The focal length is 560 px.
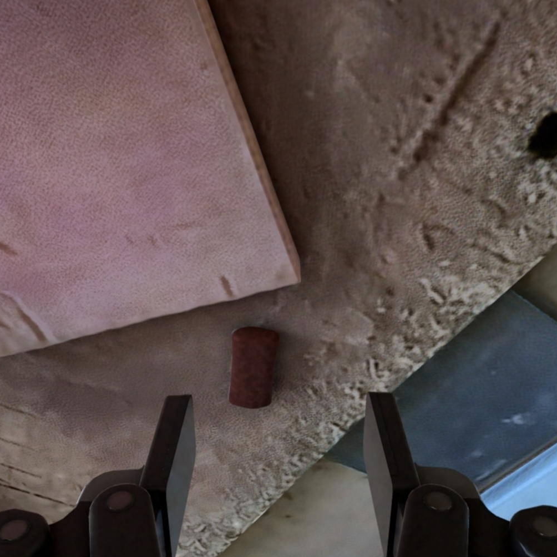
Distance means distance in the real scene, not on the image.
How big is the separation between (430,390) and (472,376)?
22mm

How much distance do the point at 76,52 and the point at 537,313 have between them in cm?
22.0

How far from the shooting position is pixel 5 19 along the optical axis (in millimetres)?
154

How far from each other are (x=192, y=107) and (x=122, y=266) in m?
0.065

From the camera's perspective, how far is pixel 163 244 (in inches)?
7.74

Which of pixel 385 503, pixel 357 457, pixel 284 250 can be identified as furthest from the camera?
pixel 357 457

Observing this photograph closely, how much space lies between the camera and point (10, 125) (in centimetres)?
17.2

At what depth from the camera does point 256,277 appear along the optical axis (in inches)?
8.05

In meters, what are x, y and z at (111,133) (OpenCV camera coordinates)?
(-0.051, -0.045, 0.173)

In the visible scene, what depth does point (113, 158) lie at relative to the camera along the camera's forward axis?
178 millimetres

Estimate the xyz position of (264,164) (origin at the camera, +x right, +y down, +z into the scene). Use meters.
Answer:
(-0.005, -0.039, 0.191)

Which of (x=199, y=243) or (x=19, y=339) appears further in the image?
(x=19, y=339)

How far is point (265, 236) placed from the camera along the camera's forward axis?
19.4 cm

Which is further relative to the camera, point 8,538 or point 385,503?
point 385,503

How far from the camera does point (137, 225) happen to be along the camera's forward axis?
0.192 m

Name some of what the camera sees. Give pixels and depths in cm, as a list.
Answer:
- dark red block (253, 351): 23.2 cm

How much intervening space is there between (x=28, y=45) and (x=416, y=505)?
0.154 meters

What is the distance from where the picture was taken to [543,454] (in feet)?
1.058
